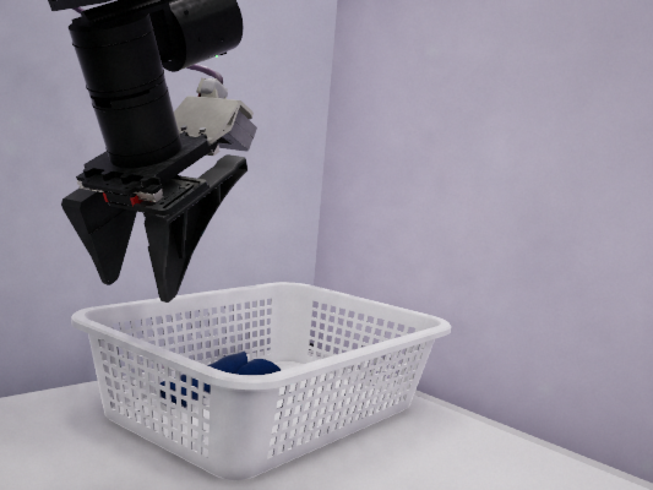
please estimate depth for the white plastic basket located at (x=286, y=423) 28.2 inches
Compute the depth difference, the point at (x=311, y=207) minus the point at (x=592, y=277). 11.7 inches
Has the point at (x=265, y=361) got more than 20 inches of space between it and the camera? (Y/N) Y
Order the point at (x=591, y=250) and the point at (x=166, y=48) by distance to the camera: which is closest? the point at (x=166, y=48)
Need depth of the point at (x=486, y=303) from the camera. 32.8 inches
Find the real distance, not the image one, between the white plastic basket located at (x=286, y=423) and the point at (x=311, y=207). 15.6 inches
